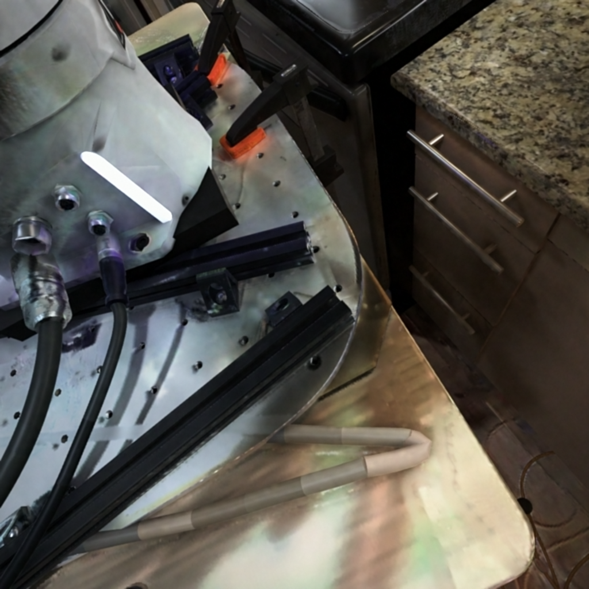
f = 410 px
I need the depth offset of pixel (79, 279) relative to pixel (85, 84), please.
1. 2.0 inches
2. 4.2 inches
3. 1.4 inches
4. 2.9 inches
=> 4
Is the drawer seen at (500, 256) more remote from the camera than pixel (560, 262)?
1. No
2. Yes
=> 2
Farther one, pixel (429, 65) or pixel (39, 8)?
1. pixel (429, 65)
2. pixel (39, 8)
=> 1
